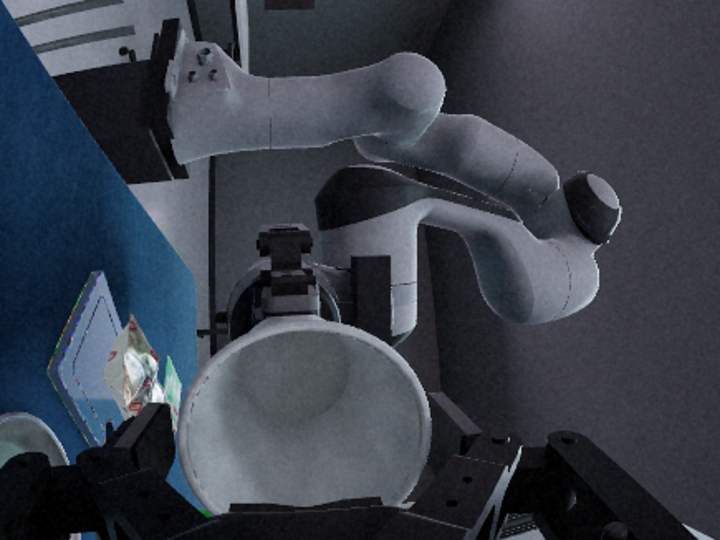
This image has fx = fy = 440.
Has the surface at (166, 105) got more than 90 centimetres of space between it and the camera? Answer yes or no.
no
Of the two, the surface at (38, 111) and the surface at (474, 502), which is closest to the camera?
the surface at (474, 502)
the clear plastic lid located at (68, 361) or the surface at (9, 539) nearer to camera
the surface at (9, 539)
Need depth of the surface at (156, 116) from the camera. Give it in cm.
roughly 49.8 centimetres
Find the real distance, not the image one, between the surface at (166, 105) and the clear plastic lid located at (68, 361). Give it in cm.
roughly 38.8 centimetres
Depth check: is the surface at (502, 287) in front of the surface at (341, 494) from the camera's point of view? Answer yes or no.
no
